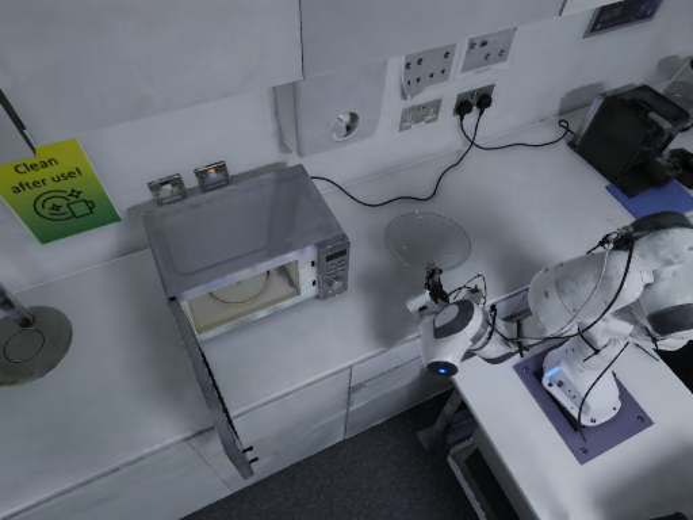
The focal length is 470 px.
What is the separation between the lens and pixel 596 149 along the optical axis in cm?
163.3

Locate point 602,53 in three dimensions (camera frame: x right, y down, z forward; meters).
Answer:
(0.902, -0.726, 1.658)

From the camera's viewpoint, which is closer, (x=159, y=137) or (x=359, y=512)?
(x=159, y=137)

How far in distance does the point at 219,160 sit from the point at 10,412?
0.793m

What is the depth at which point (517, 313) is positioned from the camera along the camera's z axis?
1619 millimetres

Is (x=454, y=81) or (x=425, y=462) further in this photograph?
(x=425, y=462)

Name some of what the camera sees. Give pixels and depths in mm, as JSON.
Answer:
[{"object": "microwave", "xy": [233, 266], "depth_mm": 1075}, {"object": "black coffee machine", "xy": [620, 129], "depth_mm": 1522}, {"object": "glass turntable plate", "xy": [414, 236], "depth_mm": 1386}]

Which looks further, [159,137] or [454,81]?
[454,81]

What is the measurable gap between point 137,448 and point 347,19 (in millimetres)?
1008

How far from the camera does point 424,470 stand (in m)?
1.917

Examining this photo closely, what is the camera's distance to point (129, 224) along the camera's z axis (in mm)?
1303

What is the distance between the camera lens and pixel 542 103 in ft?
5.660

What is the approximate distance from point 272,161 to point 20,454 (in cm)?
93.9

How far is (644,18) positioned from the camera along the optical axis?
1609 mm

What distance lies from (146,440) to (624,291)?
1035 mm

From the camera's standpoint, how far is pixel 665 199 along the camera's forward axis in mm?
1589

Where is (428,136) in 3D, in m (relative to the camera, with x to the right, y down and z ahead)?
(0.274, -0.415, 1.581)

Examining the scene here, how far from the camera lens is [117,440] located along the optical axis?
109.1 cm
